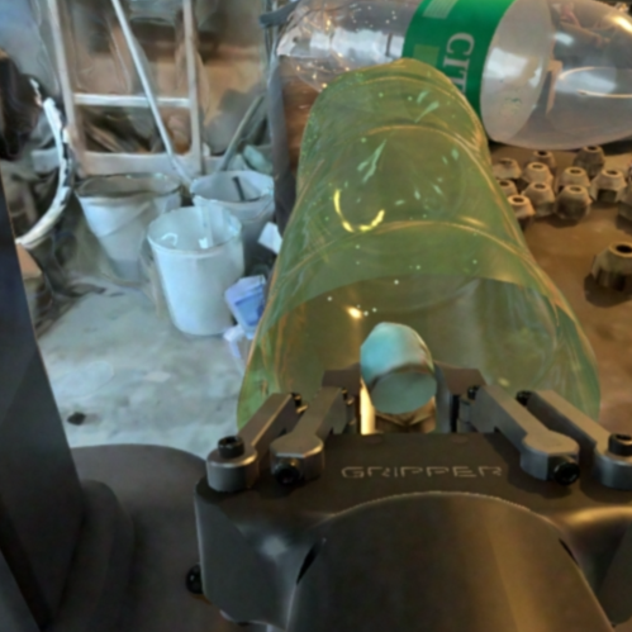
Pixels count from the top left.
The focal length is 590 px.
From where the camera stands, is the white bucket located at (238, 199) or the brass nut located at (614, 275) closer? the brass nut
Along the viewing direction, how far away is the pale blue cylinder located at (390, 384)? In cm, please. 20.6 centimetres
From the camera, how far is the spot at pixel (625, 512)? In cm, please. 10.3 centimetres
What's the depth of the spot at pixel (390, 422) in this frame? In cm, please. 22.9 centimetres
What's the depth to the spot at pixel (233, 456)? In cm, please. 11.6 centimetres
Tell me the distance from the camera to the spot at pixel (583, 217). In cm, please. 37.1 centimetres
